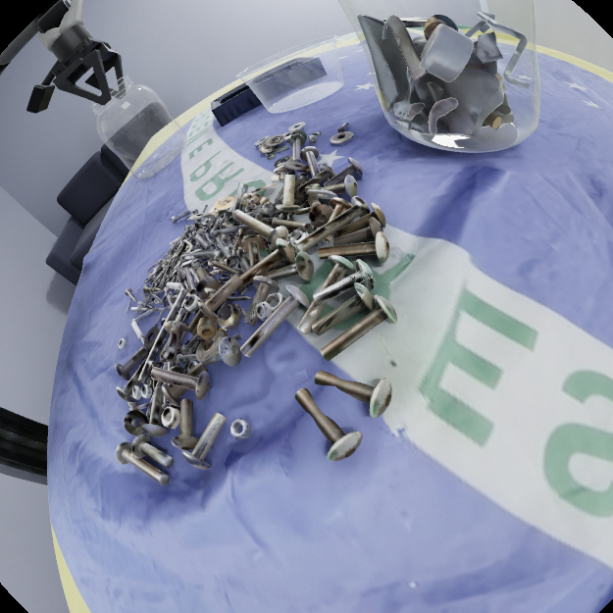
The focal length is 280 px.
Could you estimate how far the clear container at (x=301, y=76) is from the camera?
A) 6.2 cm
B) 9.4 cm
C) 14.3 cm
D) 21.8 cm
D)
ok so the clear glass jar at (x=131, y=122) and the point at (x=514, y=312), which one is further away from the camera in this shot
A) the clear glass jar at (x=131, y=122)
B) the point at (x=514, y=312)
A)
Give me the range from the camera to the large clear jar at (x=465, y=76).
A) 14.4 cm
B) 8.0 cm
B)
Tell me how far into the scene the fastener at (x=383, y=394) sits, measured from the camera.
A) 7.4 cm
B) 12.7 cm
A)
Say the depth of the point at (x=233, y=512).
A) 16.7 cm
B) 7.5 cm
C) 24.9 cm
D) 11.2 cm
B)
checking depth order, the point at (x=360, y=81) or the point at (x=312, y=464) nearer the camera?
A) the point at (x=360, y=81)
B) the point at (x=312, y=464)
B)
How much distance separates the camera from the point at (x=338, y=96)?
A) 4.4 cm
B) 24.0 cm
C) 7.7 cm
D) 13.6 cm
B)
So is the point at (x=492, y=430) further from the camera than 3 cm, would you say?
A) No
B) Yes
B)
